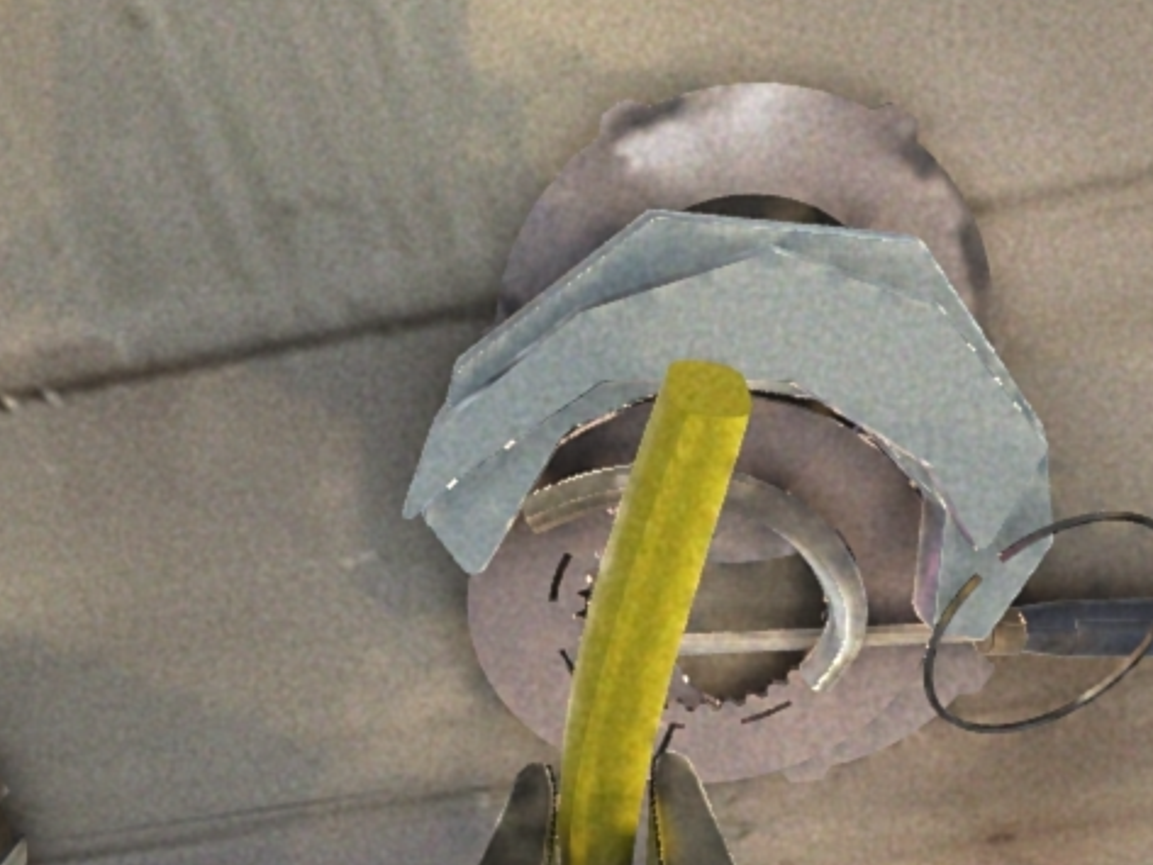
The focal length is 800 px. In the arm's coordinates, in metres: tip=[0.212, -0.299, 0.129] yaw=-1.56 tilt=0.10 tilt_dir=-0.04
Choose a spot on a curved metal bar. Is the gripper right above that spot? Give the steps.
Curved metal bar: at (842, 598)
Where the gripper would land: (608, 506)
Error right in the picture: about 0.049 m
Error up in the picture: about -0.020 m
Picture right, in the arm's axes = (cos(yaw), sin(yaw)) = (cos(-1.56), sin(-1.56)) = (0.011, -1.000)
Picture up, in the arm's axes = (-sin(yaw), cos(yaw)) = (1.000, 0.011)
Move = error right * picture right + error up * picture up = 0.049 * (0.011, -1.000) + (-0.020) * (1.000, 0.011) = (-0.019, -0.049) m
Target = tip + move = (0.212, -0.299) + (-0.019, -0.049) = (0.193, -0.348) m
Distance to move = sqrt((-0.019)^2 + (-0.049)^2) = 0.053 m
Lined up (within 0.02 m)? 0.053 >= 0.02, so no
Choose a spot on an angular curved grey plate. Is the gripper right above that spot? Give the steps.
Angular curved grey plate: at (942, 420)
Where the gripper would land: (608, 506)
Error right in the picture: about 0.059 m
Error up in the picture: about 0.025 m
Picture right, in the arm's axes = (cos(yaw), sin(yaw)) = (cos(-1.56), sin(-1.56)) = (0.011, -1.000)
Picture up, in the arm's axes = (-sin(yaw), cos(yaw)) = (1.000, 0.011)
Move = error right * picture right + error up * picture up = 0.059 * (0.011, -1.000) + 0.025 * (1.000, 0.011) = (0.026, -0.059) m
Target = tip + move = (0.212, -0.299) + (0.026, -0.059) = (0.238, -0.358) m
Distance to move = sqrt(0.026^2 + (-0.059)^2) = 0.064 m
Lined up (within 0.02 m)? 0.064 >= 0.02, so no
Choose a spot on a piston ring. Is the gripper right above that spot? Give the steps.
Piston ring: at (1095, 690)
Where the gripper would land: (608, 506)
Error right in the picture: about 0.110 m
Error up in the picture: about -0.045 m
Picture right, in the arm's axes = (cos(yaw), sin(yaw)) = (cos(-1.56), sin(-1.56)) = (0.011, -1.000)
Picture up, in the arm's axes = (-sin(yaw), cos(yaw)) = (1.000, 0.011)
Move = error right * picture right + error up * picture up = 0.110 * (0.011, -1.000) + (-0.045) * (1.000, 0.011) = (-0.044, -0.110) m
Target = tip + move = (0.212, -0.299) + (-0.044, -0.110) = (0.168, -0.409) m
Distance to move = sqrt((-0.044)^2 + (-0.110)^2) = 0.118 m
Lined up (within 0.02 m)? 0.118 >= 0.02, so no
